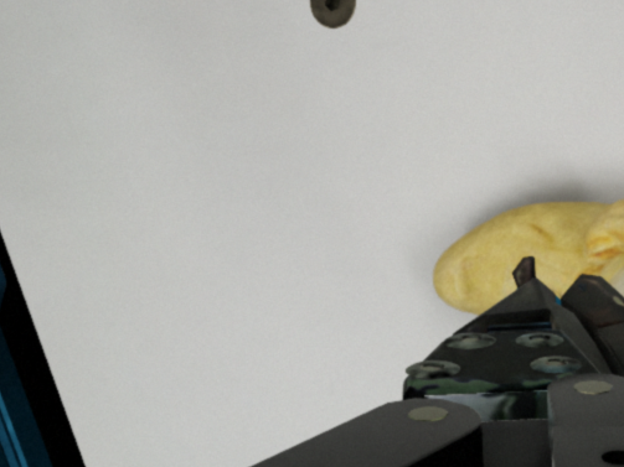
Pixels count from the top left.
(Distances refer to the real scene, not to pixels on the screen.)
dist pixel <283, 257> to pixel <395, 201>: 5.8 centimeters
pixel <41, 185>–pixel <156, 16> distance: 10.4 centimeters
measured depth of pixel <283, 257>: 44.1 centimeters
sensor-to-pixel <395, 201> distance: 41.1 centimeters
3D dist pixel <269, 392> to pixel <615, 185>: 17.6 centimeters
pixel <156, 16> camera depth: 44.5 centimeters
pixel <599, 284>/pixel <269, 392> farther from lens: Pixel <269, 392>
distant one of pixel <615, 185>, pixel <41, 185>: Pixel <41, 185>
